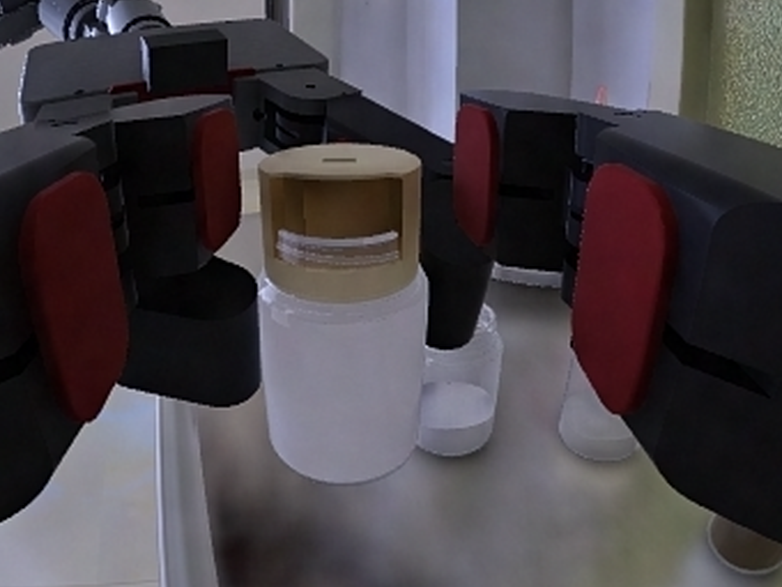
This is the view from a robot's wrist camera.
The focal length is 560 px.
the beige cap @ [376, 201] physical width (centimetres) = 4
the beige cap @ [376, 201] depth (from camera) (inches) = 6
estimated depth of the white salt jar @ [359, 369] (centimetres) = 15
